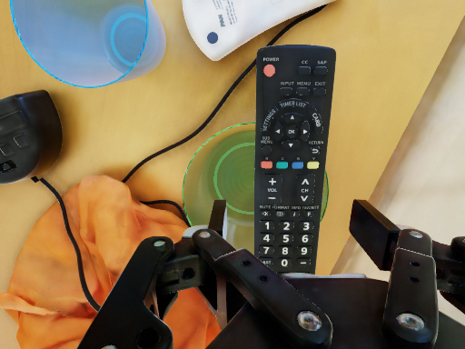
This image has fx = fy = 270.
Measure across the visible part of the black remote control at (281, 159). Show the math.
Real size ≈ 5.0 cm
Opposite edges: (254, 159), (325, 160)
Apparent size = √((325 − 254)² + (160 − 159)²) = 71 px
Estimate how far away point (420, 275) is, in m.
0.083
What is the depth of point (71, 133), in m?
0.255
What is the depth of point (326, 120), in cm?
17.9
